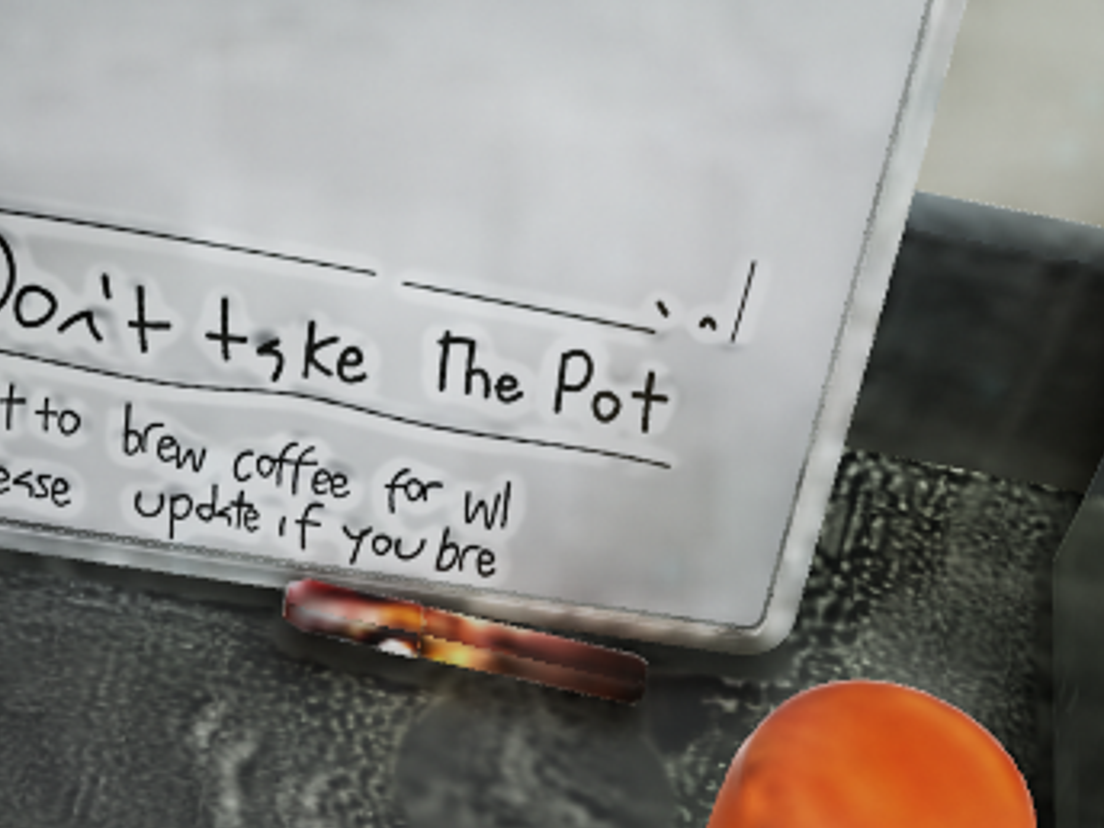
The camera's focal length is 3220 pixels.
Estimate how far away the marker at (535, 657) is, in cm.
95.2
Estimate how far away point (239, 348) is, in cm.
92.6
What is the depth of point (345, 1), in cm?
86.8
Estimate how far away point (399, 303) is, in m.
0.917
